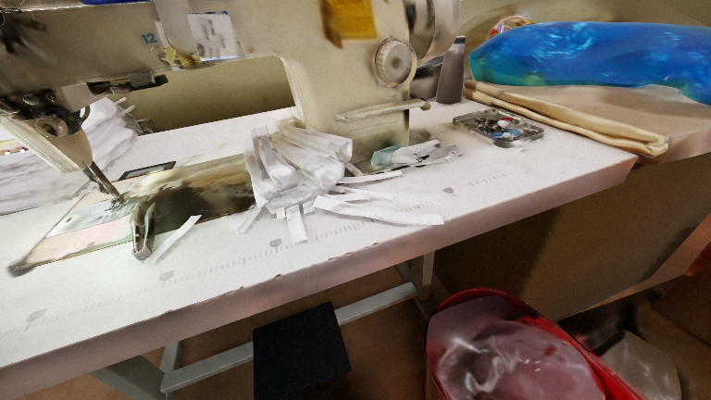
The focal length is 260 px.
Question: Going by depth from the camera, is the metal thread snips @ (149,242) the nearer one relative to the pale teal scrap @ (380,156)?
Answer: yes

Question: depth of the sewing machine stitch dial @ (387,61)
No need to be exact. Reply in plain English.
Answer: The camera is separated from the sewing machine stitch dial @ (387,61) by 29 cm.

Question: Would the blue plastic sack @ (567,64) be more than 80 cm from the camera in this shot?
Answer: no

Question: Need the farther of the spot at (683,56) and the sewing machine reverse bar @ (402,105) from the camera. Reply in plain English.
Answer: Between the spot at (683,56) and the sewing machine reverse bar @ (402,105), the greater distance from the camera belongs to the spot at (683,56).

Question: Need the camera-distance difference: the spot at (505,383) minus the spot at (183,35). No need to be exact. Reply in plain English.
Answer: The depth of the spot at (505,383) exceeds that of the spot at (183,35) by 20 cm.

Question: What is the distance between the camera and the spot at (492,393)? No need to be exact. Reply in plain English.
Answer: The distance from the camera to the spot at (492,393) is 45 cm.

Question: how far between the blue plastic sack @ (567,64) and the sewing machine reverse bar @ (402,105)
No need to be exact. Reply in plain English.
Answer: The Euclidean distance from the blue plastic sack @ (567,64) to the sewing machine reverse bar @ (402,105) measures 44 cm.

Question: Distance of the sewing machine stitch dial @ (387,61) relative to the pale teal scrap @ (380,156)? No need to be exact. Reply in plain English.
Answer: Measured point to point, the pale teal scrap @ (380,156) and the sewing machine stitch dial @ (387,61) are 11 cm apart.

